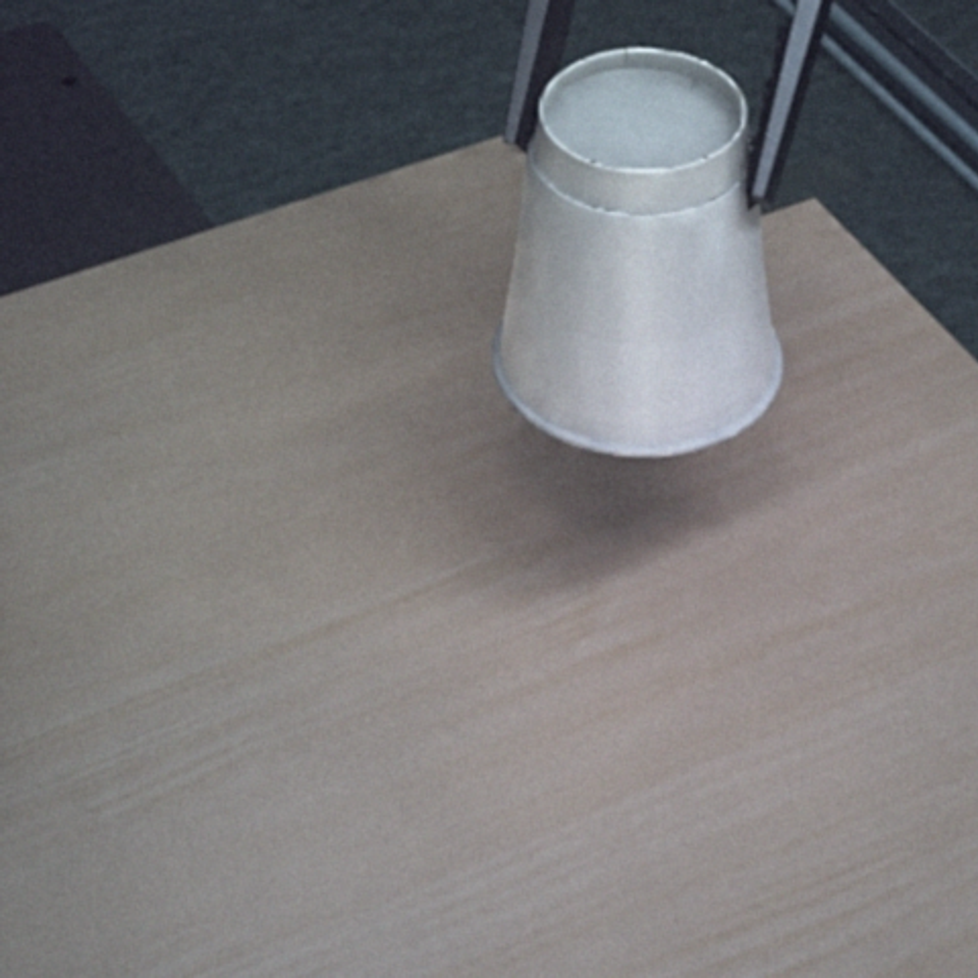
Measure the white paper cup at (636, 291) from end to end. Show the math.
Actual span ≈ 11.7 cm
Endpoints: (636, 48), (636, 455)
Apparent span = 455 − 48 = 407 px
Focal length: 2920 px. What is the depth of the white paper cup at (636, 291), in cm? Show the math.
Distance = focal length × actual span ÷ apparent span = 2920 × 11.7 ÷ 407 = 83.9 cm
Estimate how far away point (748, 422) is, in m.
0.859
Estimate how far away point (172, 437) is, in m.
0.938
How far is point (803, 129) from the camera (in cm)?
230.3
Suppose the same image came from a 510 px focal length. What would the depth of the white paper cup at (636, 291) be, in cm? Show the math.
Distance = focal length × actual span ÷ apparent span = 510 × 11.7 ÷ 407 = 14.7 cm
